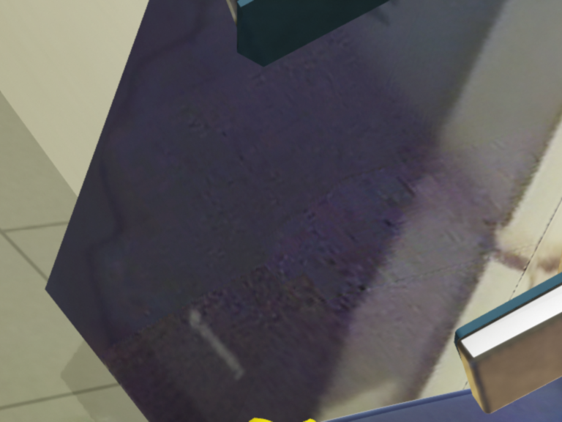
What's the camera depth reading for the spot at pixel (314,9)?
Its depth is about 42.3 centimetres.

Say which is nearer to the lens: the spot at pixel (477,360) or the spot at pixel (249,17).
Going with the spot at pixel (477,360).

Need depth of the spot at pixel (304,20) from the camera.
That's 42.4 centimetres.

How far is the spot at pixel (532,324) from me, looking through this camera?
It's roughly 35.1 centimetres from the lens.

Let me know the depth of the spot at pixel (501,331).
It's roughly 35.2 centimetres from the lens.

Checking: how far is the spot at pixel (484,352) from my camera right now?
Estimated at 35.0 centimetres.

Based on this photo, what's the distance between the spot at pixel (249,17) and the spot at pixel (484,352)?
Around 10.3 centimetres.

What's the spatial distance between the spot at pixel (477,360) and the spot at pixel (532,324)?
The distance is about 1.2 centimetres.

